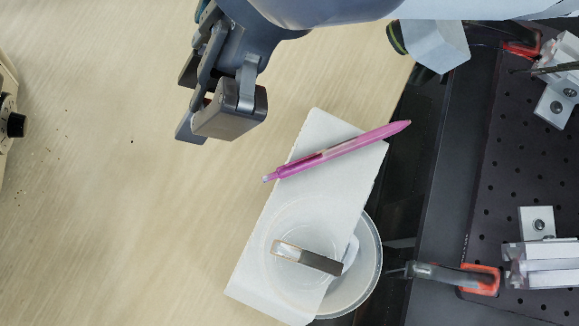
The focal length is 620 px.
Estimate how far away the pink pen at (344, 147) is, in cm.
55.4
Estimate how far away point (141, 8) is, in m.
0.588
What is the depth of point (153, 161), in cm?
56.5
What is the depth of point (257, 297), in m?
0.513
